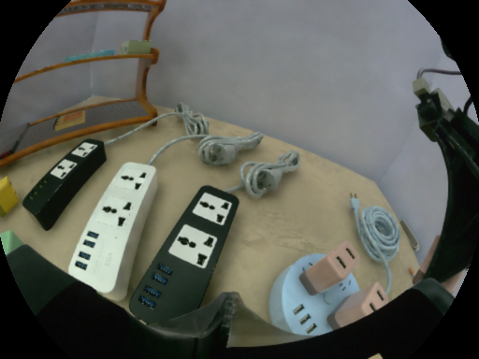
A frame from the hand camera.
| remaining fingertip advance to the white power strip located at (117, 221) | 0.038 m. |
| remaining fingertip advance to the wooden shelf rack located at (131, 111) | 0.283 m. |
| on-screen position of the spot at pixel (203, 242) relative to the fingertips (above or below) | Above. |
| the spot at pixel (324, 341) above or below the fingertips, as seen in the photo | Below. |
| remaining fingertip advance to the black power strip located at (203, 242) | 0.048 m. |
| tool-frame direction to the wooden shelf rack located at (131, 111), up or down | Up. |
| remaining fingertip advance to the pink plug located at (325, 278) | 0.011 m. |
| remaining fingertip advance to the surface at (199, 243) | 0.047 m. |
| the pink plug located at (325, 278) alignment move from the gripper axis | Right 0.076 m, down 0.011 m. |
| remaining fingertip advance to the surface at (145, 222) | 0.076 m. |
